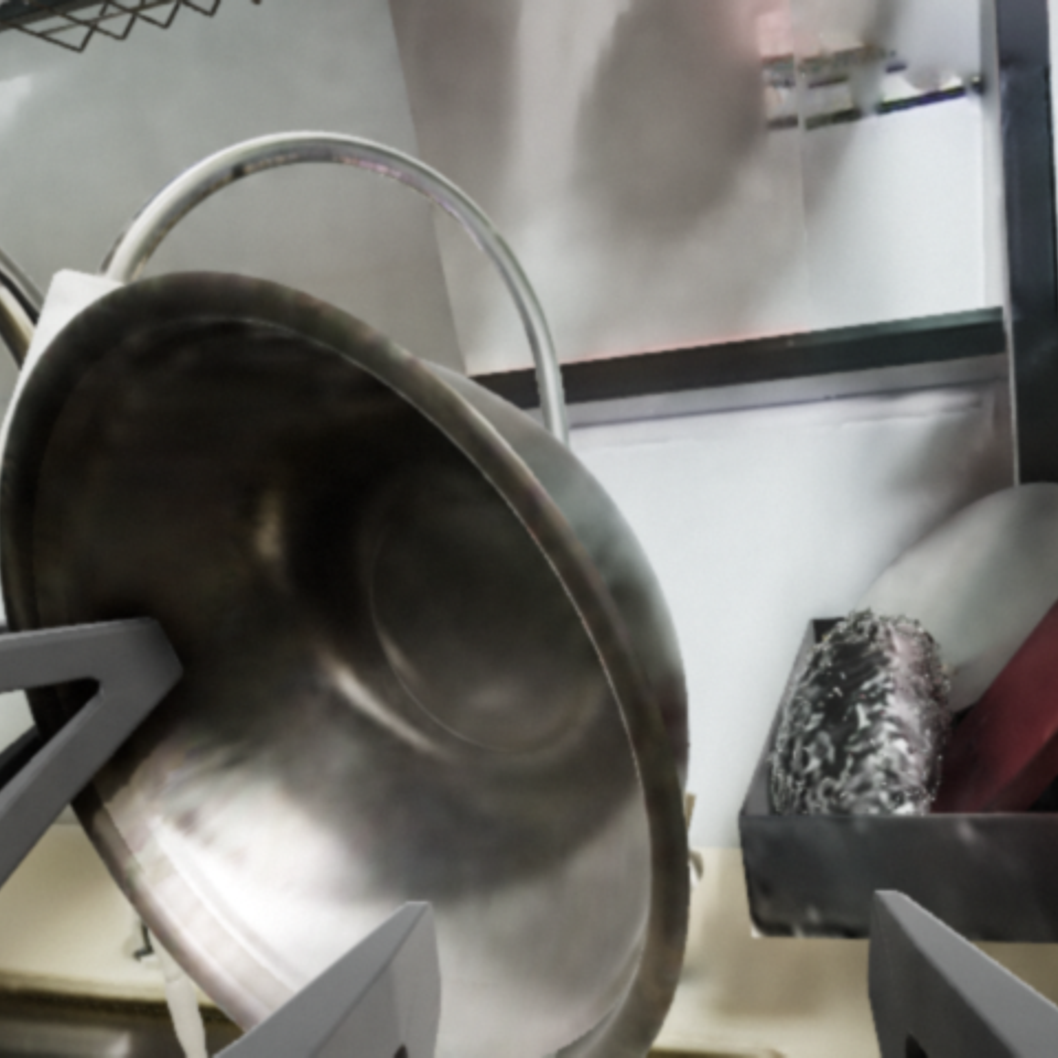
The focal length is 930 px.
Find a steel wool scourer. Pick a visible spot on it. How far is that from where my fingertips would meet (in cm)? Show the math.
Where the fingertips would meet: at (653, 942), depth: about 10.7 cm
Steel wool scourer: at (845, 741), depth: about 26.8 cm
Ahead = object depth - fingertip depth = 26.8 - 10.7 = 16.1 cm
Right of the fingertips: about 5.8 cm
Down from the fingertips: about 1.3 cm
Distance = sqrt(ahead^2 + right^2 + down^2) = sqrt(16.1^2 + 5.8^2 + 1.3^2) = 17.2 cm
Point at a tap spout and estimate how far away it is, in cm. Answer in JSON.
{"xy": [208, 170], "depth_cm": 25.3}
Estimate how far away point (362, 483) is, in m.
0.205
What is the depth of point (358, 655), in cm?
22.3
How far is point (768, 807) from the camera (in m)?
0.282
